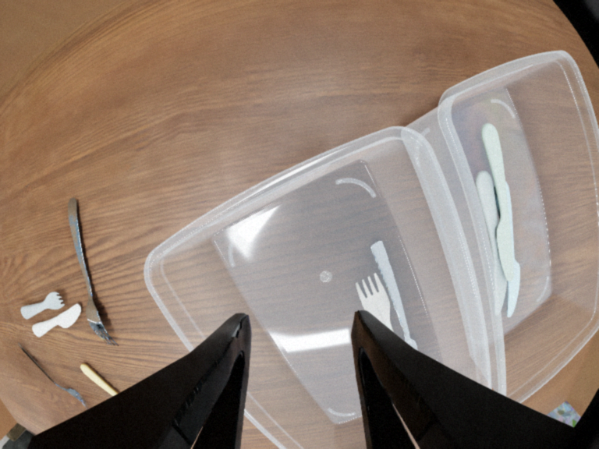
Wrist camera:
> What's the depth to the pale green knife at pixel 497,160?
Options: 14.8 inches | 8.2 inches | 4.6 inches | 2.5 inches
8.2 inches
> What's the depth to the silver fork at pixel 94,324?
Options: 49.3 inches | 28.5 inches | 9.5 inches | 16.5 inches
9.5 inches
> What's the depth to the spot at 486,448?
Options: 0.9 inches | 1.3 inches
0.9 inches
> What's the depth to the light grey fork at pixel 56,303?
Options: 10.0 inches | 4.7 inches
10.0 inches
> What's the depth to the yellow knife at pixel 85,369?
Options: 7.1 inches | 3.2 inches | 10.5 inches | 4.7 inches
10.5 inches
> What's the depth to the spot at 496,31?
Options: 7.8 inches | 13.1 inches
7.8 inches
